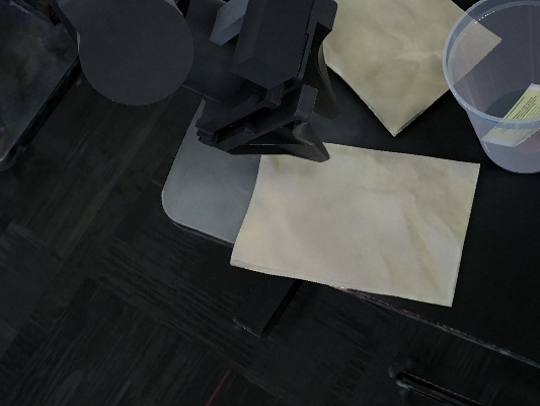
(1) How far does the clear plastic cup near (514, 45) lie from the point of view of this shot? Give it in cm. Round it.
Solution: ~60 cm.
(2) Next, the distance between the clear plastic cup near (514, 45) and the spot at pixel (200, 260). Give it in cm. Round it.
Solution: ~126 cm.
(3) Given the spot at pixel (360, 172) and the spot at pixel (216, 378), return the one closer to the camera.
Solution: The spot at pixel (360, 172).
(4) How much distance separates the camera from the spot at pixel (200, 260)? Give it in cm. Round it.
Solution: ~180 cm.
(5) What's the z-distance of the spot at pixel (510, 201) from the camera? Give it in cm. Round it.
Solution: ~62 cm.
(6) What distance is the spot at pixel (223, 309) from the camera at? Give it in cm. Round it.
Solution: ~175 cm.
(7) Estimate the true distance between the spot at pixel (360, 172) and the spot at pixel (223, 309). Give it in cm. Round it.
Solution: ~112 cm.
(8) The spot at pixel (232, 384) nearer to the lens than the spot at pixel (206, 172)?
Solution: Nope.
